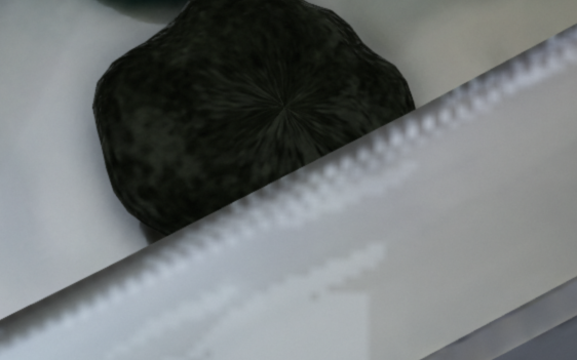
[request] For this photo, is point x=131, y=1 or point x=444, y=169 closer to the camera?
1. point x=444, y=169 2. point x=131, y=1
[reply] 1. point x=444, y=169
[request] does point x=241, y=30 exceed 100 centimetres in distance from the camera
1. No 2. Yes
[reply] 1. No
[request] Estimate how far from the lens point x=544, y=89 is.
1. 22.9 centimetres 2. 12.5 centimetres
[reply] 1. 22.9 centimetres
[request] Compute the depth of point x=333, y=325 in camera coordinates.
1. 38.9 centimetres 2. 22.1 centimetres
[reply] 2. 22.1 centimetres
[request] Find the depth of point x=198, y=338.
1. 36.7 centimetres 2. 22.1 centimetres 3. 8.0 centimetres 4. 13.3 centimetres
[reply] 2. 22.1 centimetres
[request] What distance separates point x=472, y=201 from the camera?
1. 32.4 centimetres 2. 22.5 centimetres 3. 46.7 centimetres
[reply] 2. 22.5 centimetres
